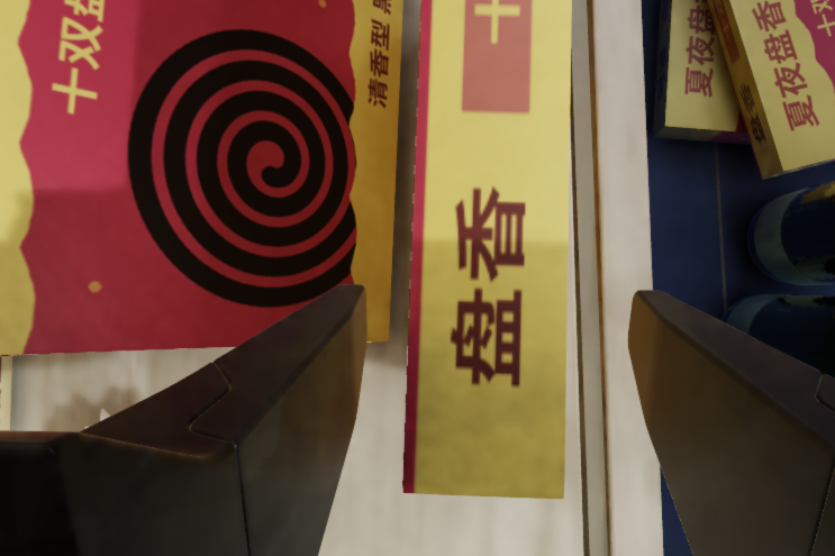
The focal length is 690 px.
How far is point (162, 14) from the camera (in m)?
0.169
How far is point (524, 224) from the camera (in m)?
0.100
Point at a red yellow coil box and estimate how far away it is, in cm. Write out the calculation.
Pixel: (484, 70)
Edge pixels: (415, 140), (569, 142)
Span in the image = √((569 - 415)² + (142 - 140)²) = 154 px
Physical span ≈ 2.3 cm
Distance = focal length × physical span / span in the image = 690 × 2.3 / 154 = 10.3 cm
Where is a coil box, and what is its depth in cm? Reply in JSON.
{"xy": [687, 66], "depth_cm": 32.6}
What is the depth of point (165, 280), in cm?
16.6
